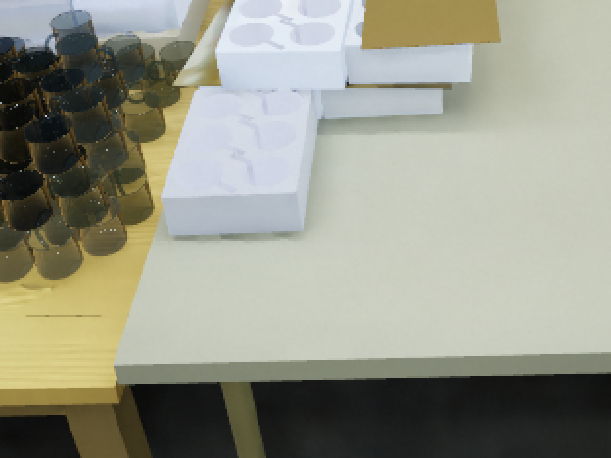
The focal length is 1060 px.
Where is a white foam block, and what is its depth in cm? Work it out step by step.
Position in the image: (216, 165)
Opposite edges: (172, 160), (311, 163)
Size in the image = √((311 − 172)² + (163 − 160)²) = 139 px
Physical size ≈ 15.8 cm
Distance = focal length × physical size / size in the image = 1060 × 15.8 / 139 = 120.5 cm
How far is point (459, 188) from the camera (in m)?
1.205
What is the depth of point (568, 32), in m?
1.467
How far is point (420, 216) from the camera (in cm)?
117.2
